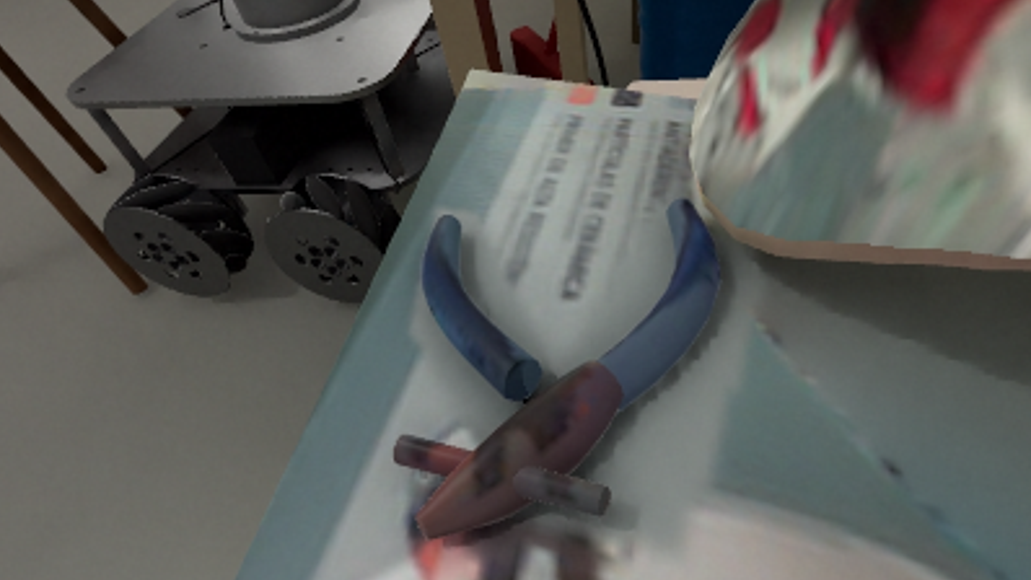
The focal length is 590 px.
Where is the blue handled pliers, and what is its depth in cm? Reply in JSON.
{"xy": [506, 475], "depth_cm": 11.6}
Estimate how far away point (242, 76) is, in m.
0.777
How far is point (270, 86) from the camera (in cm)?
74.8
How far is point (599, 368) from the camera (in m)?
0.128
